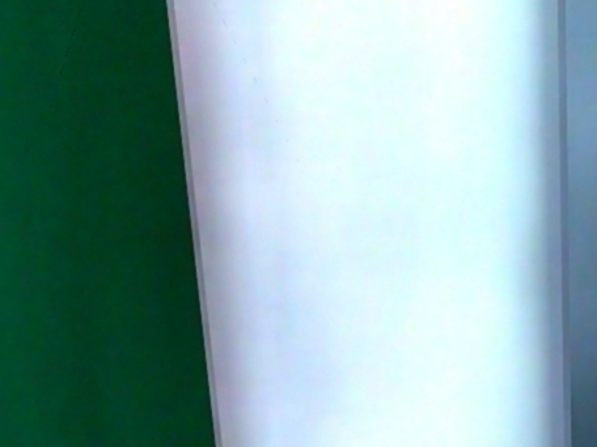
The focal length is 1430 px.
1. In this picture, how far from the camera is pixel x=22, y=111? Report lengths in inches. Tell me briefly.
Maybe 7 inches.
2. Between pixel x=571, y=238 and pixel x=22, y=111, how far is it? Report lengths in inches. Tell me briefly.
It comes to 3 inches.
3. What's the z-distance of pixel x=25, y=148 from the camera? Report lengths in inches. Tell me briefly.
The camera is 7 inches from pixel x=25, y=148.
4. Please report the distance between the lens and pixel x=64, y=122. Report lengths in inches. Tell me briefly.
It's roughly 7 inches from the lens.
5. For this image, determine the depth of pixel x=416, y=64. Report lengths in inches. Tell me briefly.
Roughly 6 inches from the viewpoint.
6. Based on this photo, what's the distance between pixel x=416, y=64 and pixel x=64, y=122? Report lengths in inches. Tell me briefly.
Best guess: 2 inches.
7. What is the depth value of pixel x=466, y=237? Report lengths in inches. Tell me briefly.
Looks like 7 inches.
